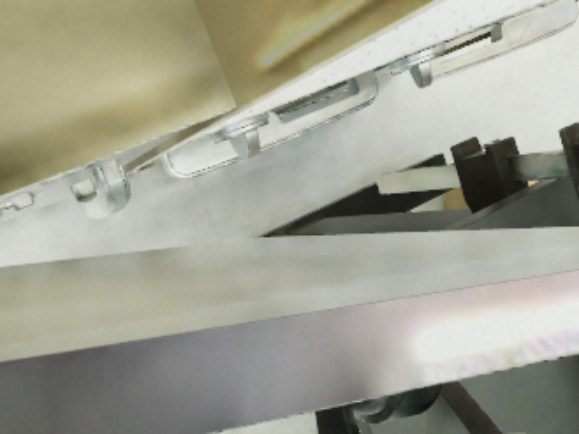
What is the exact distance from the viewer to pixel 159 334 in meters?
0.054

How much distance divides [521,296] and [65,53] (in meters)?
0.261

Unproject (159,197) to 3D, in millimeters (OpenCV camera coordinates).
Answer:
(-208, -30, 1056)

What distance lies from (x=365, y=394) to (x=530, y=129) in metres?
1.402

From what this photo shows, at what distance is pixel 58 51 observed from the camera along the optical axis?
0.936 feet

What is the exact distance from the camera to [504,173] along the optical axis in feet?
1.491

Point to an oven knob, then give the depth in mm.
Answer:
(243, 144), 558 mm

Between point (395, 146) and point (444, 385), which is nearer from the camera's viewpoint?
point (444, 385)

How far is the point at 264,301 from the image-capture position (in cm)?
7.0

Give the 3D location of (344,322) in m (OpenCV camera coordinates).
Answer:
(0.005, 0.010, 0.060)

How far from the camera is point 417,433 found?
1.254 feet

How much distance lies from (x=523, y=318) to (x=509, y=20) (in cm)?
78.8

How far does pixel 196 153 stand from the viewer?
0.630 m

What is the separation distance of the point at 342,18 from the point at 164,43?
0.115 metres

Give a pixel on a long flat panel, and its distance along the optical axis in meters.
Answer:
[80,357], 0.050 meters

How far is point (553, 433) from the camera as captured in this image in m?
0.423

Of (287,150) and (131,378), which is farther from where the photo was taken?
(287,150)

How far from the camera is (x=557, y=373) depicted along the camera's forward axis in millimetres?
425

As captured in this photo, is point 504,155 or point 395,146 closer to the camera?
point 504,155
